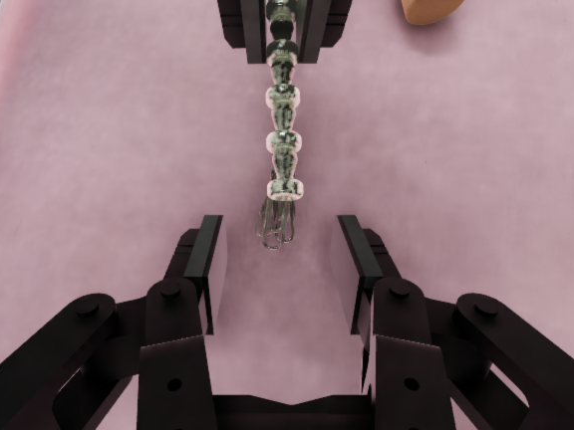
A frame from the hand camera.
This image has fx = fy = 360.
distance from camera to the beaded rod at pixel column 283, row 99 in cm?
11.8 cm or so.
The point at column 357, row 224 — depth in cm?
Roughly 12.2 cm from the viewpoint.
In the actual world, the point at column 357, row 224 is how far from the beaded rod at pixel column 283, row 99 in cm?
That's roughly 4.8 cm.
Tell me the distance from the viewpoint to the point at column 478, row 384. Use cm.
9.2 cm, roughly.
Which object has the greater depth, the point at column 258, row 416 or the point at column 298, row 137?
The point at column 298, row 137.
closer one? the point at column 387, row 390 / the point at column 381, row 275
The point at column 387, row 390 is the nearer one.
